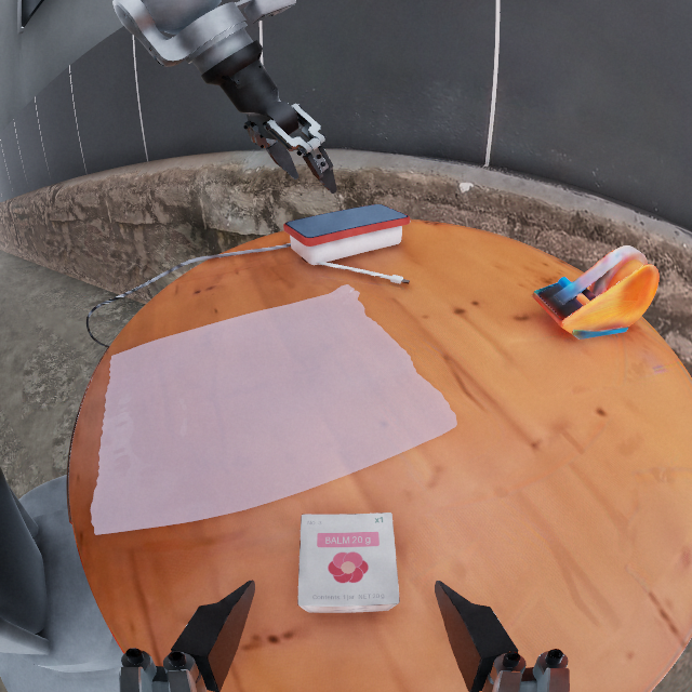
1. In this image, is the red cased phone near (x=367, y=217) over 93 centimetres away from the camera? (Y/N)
N
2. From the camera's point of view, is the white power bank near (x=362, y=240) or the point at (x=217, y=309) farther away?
the white power bank near (x=362, y=240)
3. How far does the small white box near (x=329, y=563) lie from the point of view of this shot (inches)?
about 5.0 inches
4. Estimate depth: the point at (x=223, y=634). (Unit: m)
about 0.079 metres
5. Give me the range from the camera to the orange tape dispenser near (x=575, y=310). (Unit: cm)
about 29.2 centimetres
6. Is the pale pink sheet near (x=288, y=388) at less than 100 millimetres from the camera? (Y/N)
N
